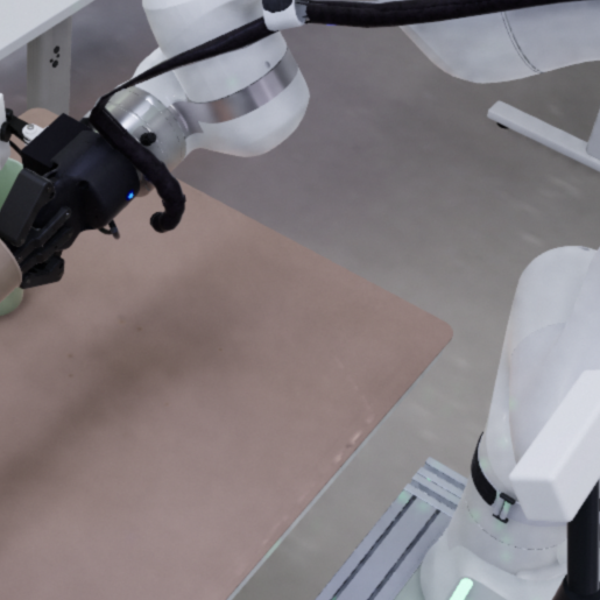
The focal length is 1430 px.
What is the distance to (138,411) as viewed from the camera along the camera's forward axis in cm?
144.4

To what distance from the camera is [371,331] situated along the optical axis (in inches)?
61.89

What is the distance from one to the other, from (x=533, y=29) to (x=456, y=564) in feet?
1.940

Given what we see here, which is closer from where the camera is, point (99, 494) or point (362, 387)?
point (99, 494)

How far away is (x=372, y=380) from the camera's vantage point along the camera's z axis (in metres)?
1.520

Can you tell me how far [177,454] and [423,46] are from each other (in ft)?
1.687

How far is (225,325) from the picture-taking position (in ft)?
5.076

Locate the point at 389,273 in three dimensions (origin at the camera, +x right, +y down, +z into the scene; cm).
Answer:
(18.5, -5.6, 296.7)

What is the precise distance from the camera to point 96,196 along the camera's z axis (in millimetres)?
1188

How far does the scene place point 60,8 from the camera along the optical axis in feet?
6.302

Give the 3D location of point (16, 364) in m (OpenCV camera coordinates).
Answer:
(-0.292, 0.066, 1.466)

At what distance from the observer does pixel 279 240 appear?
165.7cm

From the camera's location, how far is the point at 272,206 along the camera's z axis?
120.70 inches

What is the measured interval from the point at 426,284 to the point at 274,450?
1.561m

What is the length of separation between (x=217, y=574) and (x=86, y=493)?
5.93 inches

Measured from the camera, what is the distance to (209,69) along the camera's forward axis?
3.840 feet

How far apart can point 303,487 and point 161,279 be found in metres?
0.315

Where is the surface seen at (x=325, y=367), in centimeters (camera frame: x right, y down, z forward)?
(2.7, 7.2, 152.4)

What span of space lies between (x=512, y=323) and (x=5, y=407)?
507mm
